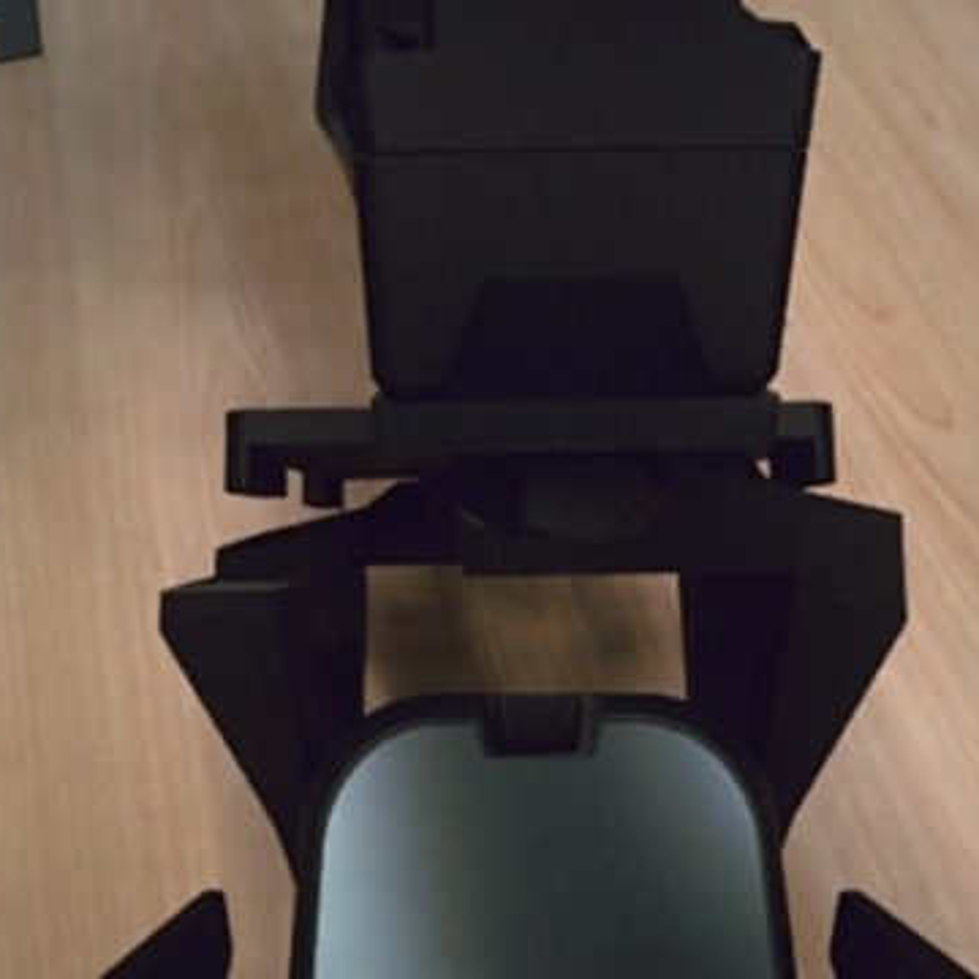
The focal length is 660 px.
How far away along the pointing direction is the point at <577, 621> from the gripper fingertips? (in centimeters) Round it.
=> Roughly 10 centimeters.
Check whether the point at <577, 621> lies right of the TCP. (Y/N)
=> Y.
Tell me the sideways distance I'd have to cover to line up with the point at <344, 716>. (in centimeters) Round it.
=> Should be 4 centimeters left.
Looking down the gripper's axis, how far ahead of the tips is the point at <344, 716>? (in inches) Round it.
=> That'd be 2 inches.
